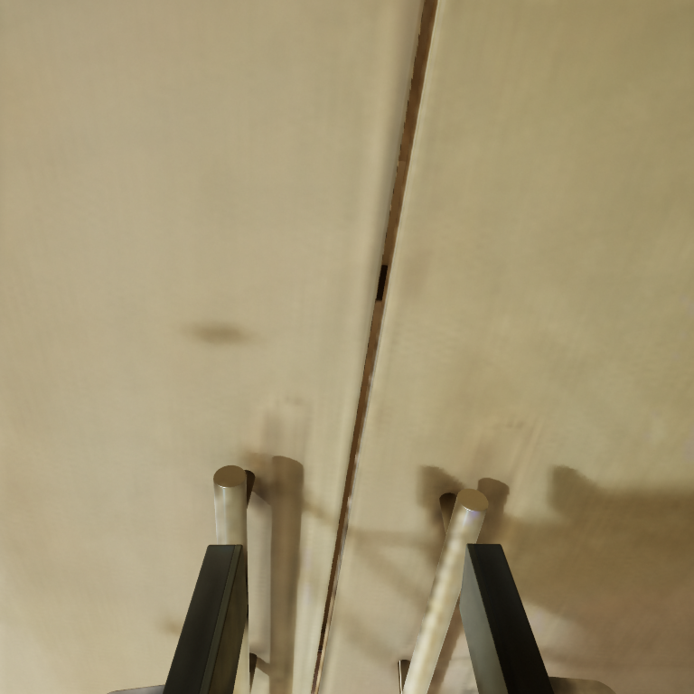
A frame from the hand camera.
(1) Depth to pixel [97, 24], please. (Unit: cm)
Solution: approximately 13.6 centimeters
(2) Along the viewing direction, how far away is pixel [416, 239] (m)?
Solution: approximately 0.164 meters
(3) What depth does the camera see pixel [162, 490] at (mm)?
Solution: approximately 224 millimeters
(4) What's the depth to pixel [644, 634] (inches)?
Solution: approximately 10.6 inches
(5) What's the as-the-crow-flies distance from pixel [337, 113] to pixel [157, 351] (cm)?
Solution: approximately 11.0 centimeters
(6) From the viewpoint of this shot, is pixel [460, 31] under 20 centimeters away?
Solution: yes
